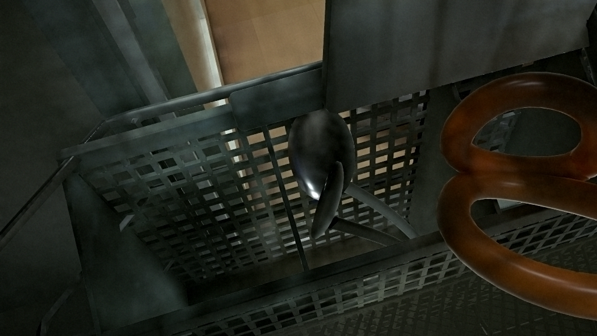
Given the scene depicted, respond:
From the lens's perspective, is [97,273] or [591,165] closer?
[591,165]

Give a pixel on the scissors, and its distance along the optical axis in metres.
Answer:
(481,258), 0.141 metres

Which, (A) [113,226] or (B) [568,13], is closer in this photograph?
(B) [568,13]

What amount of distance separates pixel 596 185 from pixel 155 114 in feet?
0.606

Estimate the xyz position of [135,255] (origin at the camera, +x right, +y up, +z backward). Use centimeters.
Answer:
(-9.1, -4.9, -24.5)

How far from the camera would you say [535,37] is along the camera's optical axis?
0.607ft

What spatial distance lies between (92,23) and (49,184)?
69mm

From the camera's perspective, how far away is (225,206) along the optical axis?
0.255 m

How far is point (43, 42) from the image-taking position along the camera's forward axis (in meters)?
0.184

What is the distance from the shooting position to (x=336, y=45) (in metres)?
0.167

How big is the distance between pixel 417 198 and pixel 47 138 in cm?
22.4

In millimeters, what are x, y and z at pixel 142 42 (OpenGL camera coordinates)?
(-79, 63, -222)

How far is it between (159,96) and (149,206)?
6.2cm

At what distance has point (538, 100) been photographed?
0.157 metres

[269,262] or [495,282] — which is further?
[269,262]

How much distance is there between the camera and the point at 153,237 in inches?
13.00

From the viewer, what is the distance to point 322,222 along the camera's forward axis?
0.175m

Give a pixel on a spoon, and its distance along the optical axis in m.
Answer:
(332, 195), 0.170 m

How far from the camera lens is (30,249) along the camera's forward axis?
30.0cm
